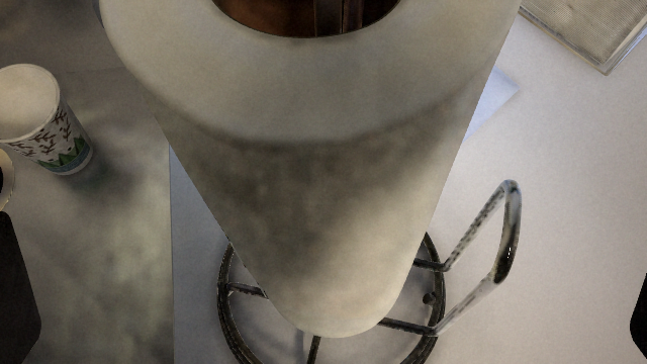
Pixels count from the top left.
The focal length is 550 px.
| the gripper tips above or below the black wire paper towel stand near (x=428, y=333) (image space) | above |
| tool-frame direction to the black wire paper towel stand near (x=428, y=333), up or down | down |
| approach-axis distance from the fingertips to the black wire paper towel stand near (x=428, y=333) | 191 millimetres |
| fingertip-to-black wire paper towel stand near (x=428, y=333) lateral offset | right: 64 millimetres |
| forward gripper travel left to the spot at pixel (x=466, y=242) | 176 millimetres |
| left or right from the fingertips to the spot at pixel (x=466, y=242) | right |
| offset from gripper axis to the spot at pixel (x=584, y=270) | right: 194 millimetres, down: 202 millimetres |
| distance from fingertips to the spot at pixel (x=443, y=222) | 353 millimetres |
